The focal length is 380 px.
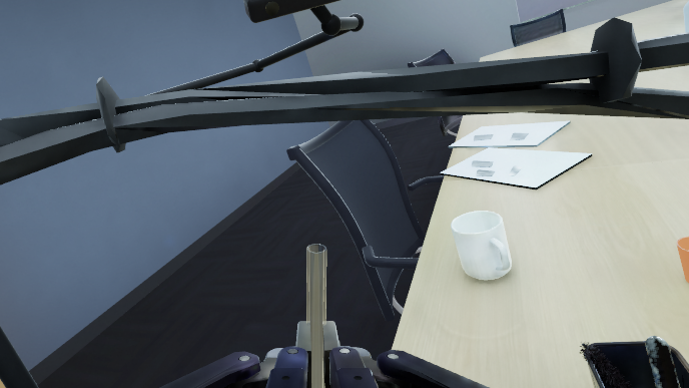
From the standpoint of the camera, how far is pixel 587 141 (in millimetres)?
1049

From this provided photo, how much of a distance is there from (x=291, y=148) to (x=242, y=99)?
908 mm

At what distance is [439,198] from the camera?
3.270 feet

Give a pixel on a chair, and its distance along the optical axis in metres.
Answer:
(384, 252), 1.204 metres

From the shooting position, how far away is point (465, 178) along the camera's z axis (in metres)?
1.061

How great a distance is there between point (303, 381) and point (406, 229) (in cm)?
121.8

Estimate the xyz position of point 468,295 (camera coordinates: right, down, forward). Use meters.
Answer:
(0.189, 0.155, 0.628)

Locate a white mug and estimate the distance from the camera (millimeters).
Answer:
(481, 258), 626 millimeters

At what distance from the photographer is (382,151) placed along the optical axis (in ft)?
4.171

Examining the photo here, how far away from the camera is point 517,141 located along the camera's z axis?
1.189 meters

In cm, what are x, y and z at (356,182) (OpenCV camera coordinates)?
(2.8, -3.8, 113.6)

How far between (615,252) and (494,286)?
18.5 centimetres

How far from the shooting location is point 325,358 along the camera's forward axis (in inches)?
6.36

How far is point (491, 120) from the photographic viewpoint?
1516 millimetres

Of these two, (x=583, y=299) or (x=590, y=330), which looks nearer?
(x=590, y=330)

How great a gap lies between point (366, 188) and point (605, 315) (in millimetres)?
722

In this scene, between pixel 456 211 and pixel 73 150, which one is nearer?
pixel 73 150

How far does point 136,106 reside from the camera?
5.4 centimetres

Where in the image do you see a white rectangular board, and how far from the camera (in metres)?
[492,167], 1.059 metres

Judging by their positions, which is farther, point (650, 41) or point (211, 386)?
point (211, 386)
